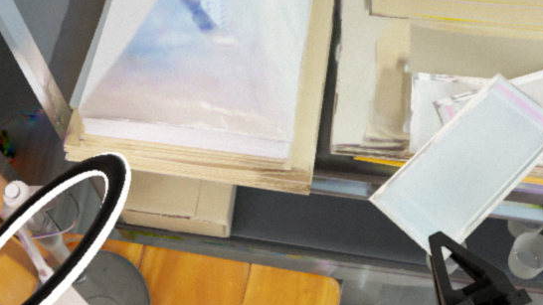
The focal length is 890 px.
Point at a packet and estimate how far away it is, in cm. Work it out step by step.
Pixel: (492, 148)
Opposite edges: (438, 132), (504, 197)
Size in the image = √((504 − 438)² + (197 − 132)²) = 93 px
Real size ≈ 9.2 cm
Distance = focal length × real size ÷ size in the image = 890 × 9.2 ÷ 93 = 88.0 cm
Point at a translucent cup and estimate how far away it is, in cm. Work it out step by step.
Pixel: (527, 247)
Opposite edges: (515, 241), (542, 269)
Size in the image = √((542 − 515)² + (269 − 241)²) = 39 px
Real size ≈ 5.4 cm
Distance = focal length × real size ÷ size in the image = 890 × 5.4 ÷ 39 = 123.2 cm
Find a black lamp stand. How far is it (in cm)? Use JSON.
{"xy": [114, 273], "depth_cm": 124.5}
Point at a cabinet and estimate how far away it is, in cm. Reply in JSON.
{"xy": [522, 210], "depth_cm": 99.9}
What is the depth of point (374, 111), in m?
1.008
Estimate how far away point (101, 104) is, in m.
0.905
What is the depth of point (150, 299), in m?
1.244
